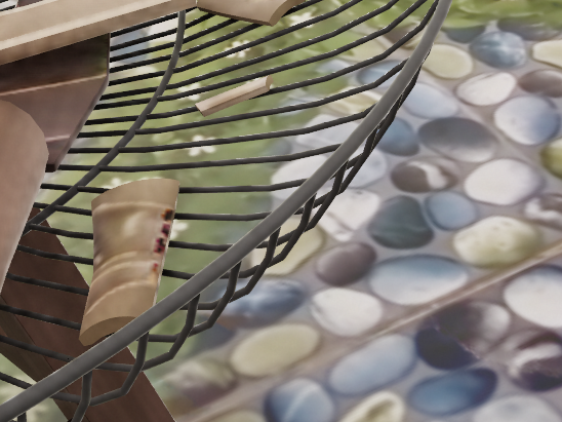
Q1. What's the length of the vector from pixel (321,367) to the short brown offcut at (271,0)?
A1. The direct distance between pixel (321,367) and the short brown offcut at (271,0) works out to 30.8 centimeters.

Q2. Find which of the short brown offcut at (271,0) and pixel (550,259) lies farther from the camera.
A2. In terms of distance to the camera, between the short brown offcut at (271,0) and pixel (550,259) the larger belongs to pixel (550,259).

Q3. Estimate depth: pixel (321,367).
A3. The estimated depth of pixel (321,367) from the camera is 66.3 centimeters.

Q4. How far is it from pixel (224,319) over to pixel (327,257)?
A4. A straight line from pixel (224,319) to pixel (327,257) would be 7.4 centimeters long.

Q5. Estimate depth: pixel (327,257).
A5. The estimated depth of pixel (327,257) from the camera is 73.2 centimeters.

Q6. Pixel (224,319) — depth?
A6. Looking through the camera, pixel (224,319) is about 70.1 centimeters away.

Q7. Please report how much more distance separates the camera from pixel (490,209) than from pixel (171,306).
A7. In this image, pixel (490,209) is behind pixel (171,306) by roughly 52.3 centimeters.

